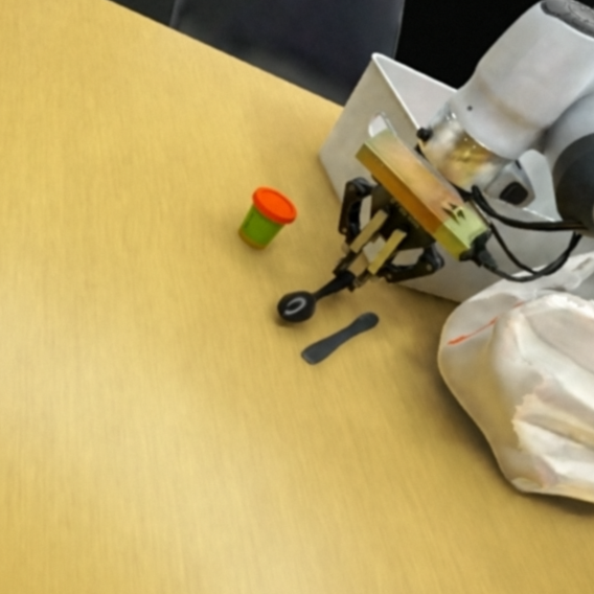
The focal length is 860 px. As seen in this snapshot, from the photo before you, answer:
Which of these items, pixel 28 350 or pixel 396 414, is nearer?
pixel 28 350

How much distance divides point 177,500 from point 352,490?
0.178m

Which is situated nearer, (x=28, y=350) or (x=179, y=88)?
(x=28, y=350)

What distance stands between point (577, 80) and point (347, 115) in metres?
0.446

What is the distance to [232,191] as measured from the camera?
1.005m

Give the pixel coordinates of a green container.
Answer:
(269, 221)

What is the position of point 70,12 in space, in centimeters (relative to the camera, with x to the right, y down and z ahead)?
(-29.4, -36.9, 112.0)

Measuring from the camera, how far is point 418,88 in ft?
3.950

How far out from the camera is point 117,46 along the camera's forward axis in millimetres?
1121

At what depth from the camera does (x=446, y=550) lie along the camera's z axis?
2.445 feet

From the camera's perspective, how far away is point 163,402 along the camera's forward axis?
0.688 m

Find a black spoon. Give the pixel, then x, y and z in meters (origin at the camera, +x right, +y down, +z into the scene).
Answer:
(291, 306), at (-0.006, 0.010, 0.848)

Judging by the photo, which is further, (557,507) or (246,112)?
(246,112)

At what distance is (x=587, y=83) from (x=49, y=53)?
601 millimetres

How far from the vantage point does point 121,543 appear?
568 mm

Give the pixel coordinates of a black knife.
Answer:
(320,350)

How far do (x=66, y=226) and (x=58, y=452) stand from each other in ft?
0.860

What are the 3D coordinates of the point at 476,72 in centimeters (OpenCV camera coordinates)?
(16.3, -20.3, 79.3)

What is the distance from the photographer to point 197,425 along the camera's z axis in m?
0.690

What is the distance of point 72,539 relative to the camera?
1.804 ft
